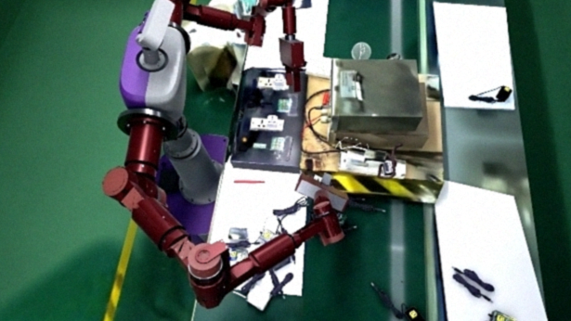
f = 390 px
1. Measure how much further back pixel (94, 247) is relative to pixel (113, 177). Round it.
roughly 1.2 m
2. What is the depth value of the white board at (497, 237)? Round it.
roughly 1.3 m
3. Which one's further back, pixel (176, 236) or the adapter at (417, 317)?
the adapter at (417, 317)
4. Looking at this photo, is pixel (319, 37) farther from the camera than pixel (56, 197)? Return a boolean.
false
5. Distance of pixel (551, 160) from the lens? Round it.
roughly 2.3 m
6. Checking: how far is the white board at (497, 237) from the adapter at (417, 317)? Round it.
roughly 0.4 m
